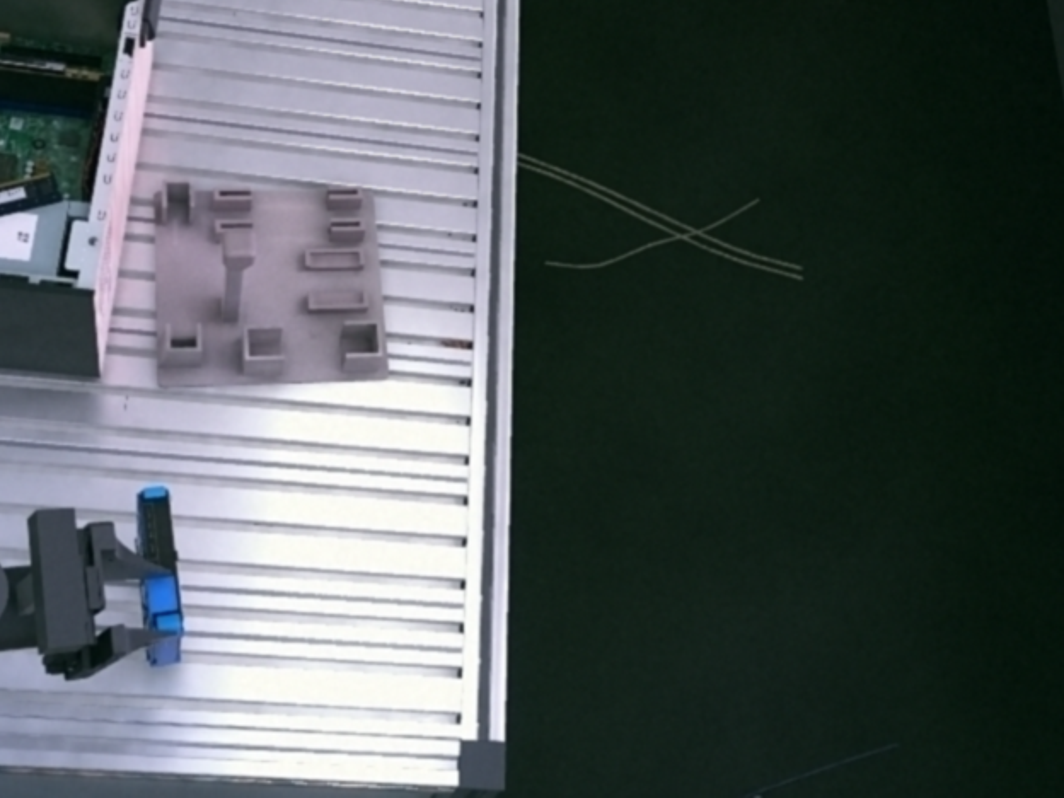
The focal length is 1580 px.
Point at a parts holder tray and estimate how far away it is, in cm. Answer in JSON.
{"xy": [263, 258], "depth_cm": 154.6}
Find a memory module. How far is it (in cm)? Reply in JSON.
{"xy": [17, 202], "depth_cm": 134.8}
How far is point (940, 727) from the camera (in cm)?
230.7
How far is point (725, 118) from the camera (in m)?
2.734
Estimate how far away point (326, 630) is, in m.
1.398
